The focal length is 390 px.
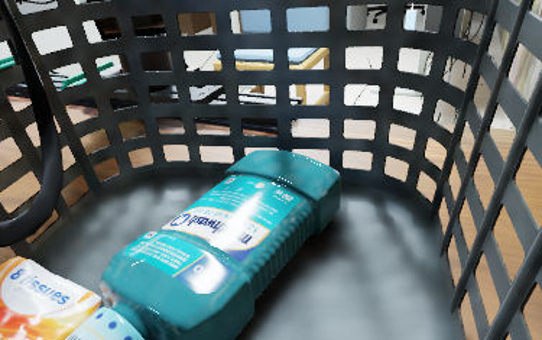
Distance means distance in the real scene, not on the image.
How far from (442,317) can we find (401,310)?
20 millimetres

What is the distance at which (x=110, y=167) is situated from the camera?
0.40 metres

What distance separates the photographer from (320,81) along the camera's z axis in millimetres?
247

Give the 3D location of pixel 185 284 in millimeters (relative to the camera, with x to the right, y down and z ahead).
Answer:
(-37, 49, 164)

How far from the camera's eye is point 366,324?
184mm

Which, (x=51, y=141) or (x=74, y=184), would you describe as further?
(x=74, y=184)

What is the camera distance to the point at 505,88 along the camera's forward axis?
0.14m

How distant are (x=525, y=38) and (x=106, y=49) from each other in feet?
0.78

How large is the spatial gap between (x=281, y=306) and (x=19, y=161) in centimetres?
17.0

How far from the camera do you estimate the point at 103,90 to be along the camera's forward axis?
0.27 meters

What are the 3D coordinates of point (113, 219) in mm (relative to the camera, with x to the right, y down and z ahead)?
(-112, 35, 276)

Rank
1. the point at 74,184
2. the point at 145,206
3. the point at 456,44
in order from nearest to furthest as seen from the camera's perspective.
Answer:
1. the point at 456,44
2. the point at 145,206
3. the point at 74,184

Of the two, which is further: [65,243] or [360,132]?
[360,132]

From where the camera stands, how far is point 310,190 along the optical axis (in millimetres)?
220

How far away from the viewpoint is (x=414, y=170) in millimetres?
240

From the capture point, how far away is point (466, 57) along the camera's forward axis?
0.19 m

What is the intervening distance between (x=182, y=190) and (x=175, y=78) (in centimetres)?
8.4
